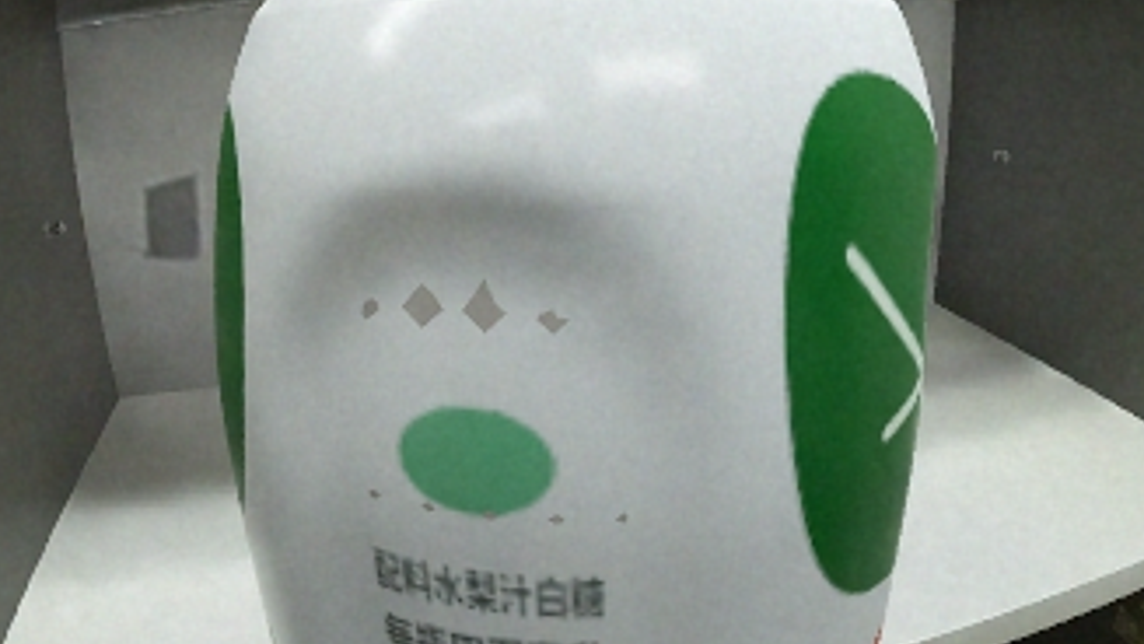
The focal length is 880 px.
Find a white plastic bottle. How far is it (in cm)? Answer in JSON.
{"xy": [669, 379], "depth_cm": 4.8}
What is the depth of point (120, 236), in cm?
41.8
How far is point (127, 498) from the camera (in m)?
0.35
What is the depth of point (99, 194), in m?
0.41
